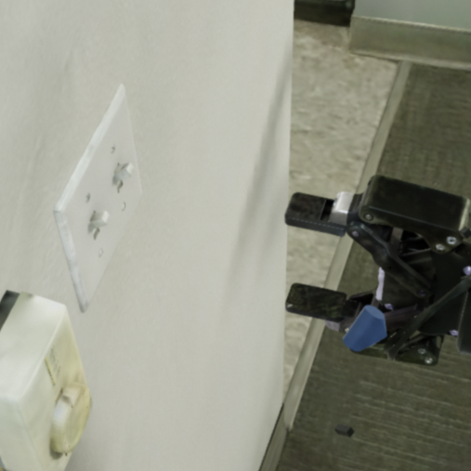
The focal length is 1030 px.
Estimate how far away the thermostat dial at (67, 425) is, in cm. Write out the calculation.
True size ≈ 4.4 cm
Edge pixels: (61, 452), (78, 382)
Size in the image = √((78 − 61)² + (452 − 382)²) = 72 px
Distance from the camera = focal length × true size ÷ size in the image = 1030 × 4.4 ÷ 72 = 62.9 cm
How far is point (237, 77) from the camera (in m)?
1.003
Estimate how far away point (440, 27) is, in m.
2.386
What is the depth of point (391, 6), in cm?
239.7
